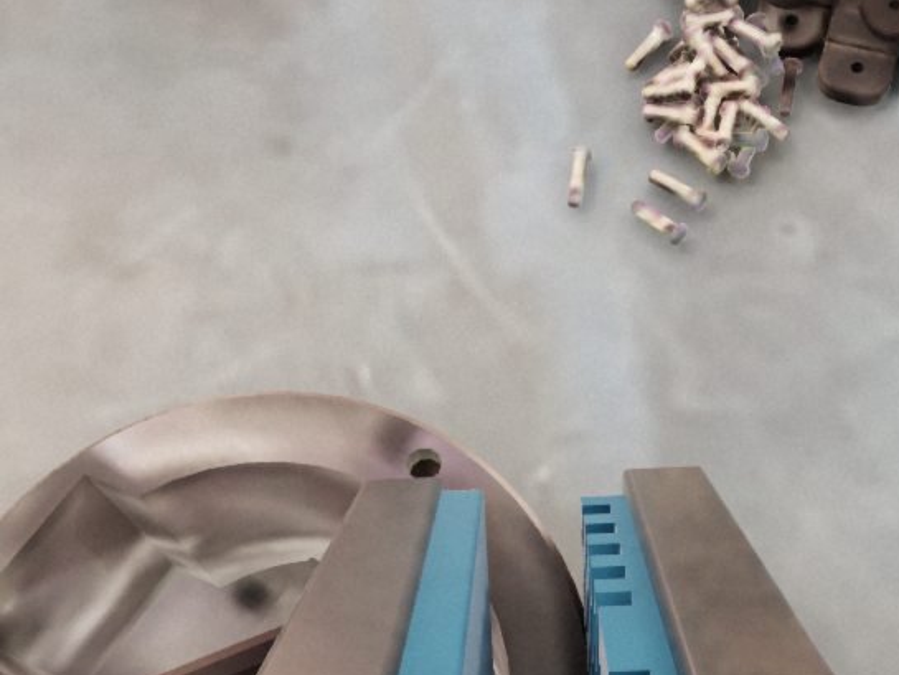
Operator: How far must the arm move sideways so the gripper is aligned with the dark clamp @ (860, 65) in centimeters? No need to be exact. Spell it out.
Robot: Right by five centimetres
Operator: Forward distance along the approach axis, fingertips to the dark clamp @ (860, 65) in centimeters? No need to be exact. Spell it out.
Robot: Ten centimetres
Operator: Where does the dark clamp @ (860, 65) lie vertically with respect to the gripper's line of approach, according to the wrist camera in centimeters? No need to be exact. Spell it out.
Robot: Up by five centimetres
